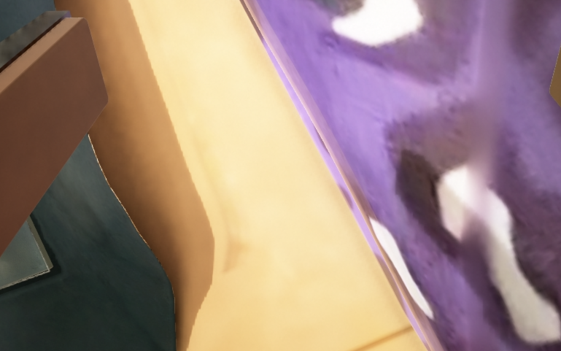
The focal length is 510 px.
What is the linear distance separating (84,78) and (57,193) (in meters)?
0.243

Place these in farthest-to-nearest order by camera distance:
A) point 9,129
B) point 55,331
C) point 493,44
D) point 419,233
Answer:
point 55,331, point 419,233, point 493,44, point 9,129

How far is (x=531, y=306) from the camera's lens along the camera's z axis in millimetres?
166

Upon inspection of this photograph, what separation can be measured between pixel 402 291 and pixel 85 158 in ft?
0.565

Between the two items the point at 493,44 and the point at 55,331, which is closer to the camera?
the point at 493,44

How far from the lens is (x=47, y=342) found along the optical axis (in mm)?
335

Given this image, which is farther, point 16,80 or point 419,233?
point 419,233

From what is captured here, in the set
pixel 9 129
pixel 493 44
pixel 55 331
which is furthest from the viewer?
pixel 55 331

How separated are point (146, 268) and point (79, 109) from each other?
23.2 centimetres

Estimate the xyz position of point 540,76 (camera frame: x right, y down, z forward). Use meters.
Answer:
(0.079, -0.030, 0.151)

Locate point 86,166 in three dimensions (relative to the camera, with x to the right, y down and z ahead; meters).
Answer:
(-0.100, -0.005, 0.272)

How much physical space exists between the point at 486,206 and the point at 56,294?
271 millimetres

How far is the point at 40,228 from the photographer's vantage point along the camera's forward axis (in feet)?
1.052

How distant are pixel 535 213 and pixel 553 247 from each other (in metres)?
0.013

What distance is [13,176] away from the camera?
0.204 feet

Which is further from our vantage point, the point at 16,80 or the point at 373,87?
the point at 373,87

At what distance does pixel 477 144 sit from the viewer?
15.8cm

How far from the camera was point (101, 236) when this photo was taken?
298 mm

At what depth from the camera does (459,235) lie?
165 millimetres

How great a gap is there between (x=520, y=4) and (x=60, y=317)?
12.22 inches

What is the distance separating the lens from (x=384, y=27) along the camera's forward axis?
15.4cm

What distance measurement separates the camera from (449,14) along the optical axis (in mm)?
151

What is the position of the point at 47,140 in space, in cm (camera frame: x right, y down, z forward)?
(-3.1, -0.5, 7.0)
